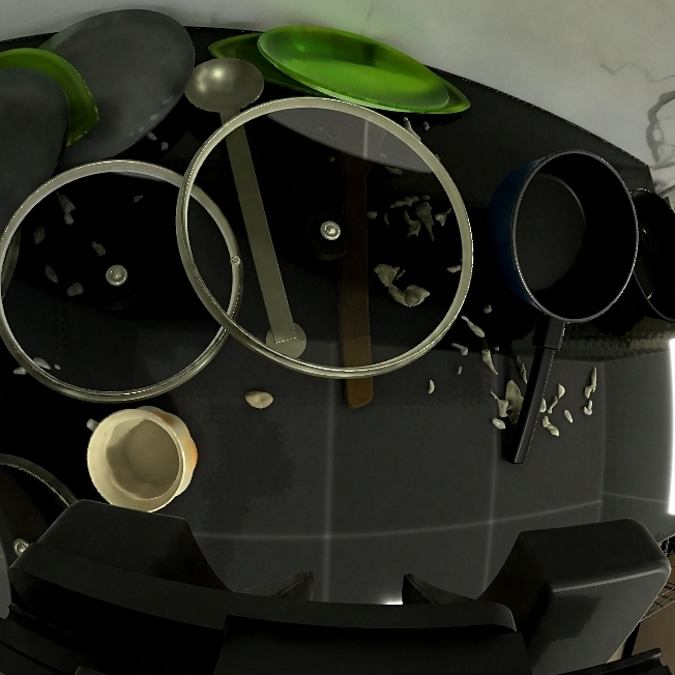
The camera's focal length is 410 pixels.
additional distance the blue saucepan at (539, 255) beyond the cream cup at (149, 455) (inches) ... 3.8
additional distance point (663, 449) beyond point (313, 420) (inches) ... 3.6
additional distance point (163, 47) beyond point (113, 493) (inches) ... 4.0
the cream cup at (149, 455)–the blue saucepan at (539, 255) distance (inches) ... 15.2
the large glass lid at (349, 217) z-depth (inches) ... 12.4
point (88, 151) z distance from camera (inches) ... 11.3
